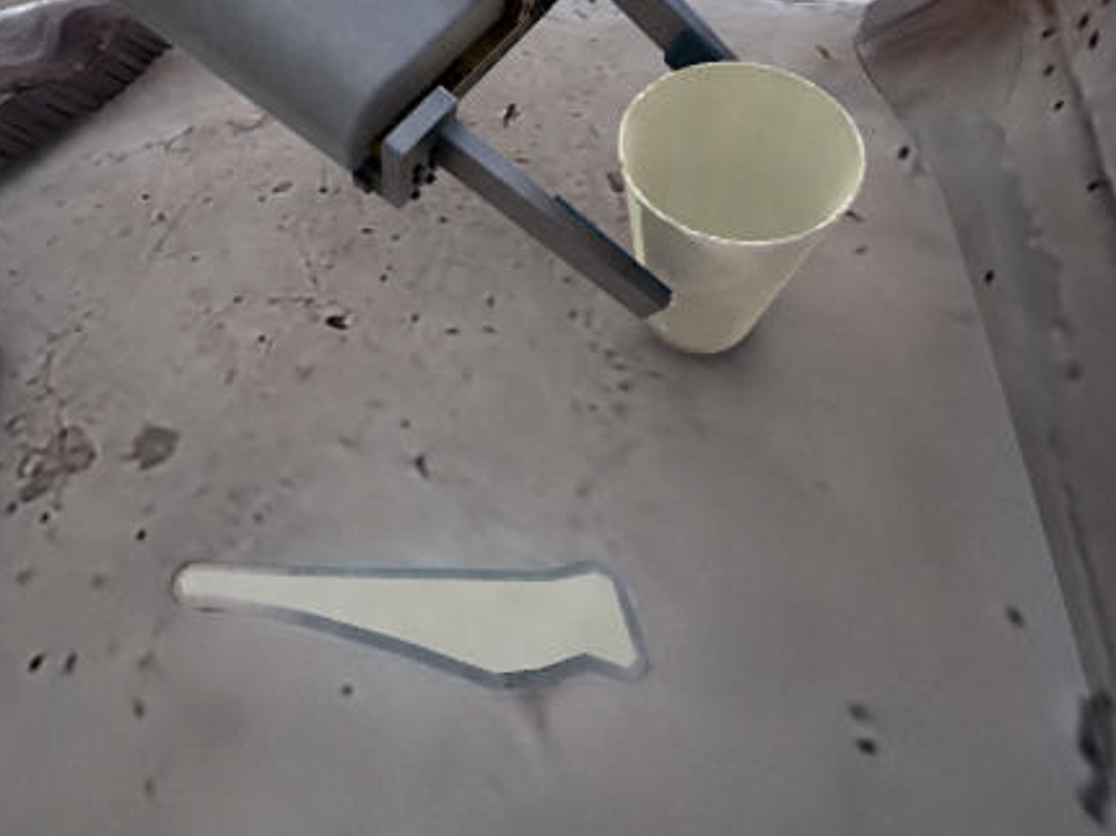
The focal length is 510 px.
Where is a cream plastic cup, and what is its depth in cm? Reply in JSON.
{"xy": [761, 209], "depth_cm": 23.8}
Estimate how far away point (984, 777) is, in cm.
19.2
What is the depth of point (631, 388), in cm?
25.5
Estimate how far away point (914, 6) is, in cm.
34.4
